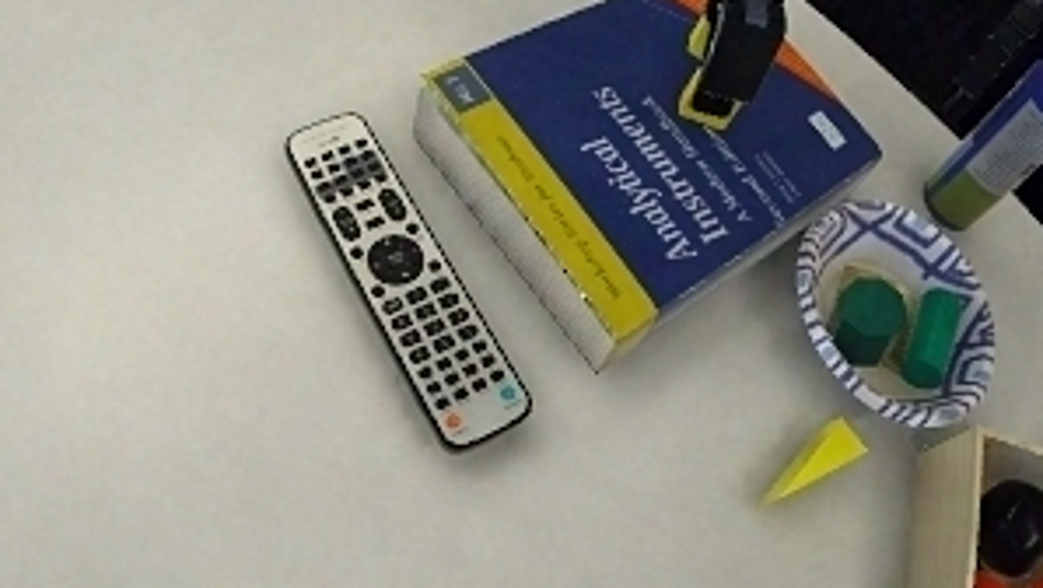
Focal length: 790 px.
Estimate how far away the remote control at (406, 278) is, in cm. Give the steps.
Physical size ≈ 5.1 cm
Endpoints: (364, 304), (446, 255)
Size in the image = √((446 - 364)² + (304 - 255)²) = 96 px
Depth = focal length · physical size / size in the image = 790 · 5.1 / 96 = 42.0 cm
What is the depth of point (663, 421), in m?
0.414
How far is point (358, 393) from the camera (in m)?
0.396
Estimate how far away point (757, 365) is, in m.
0.437
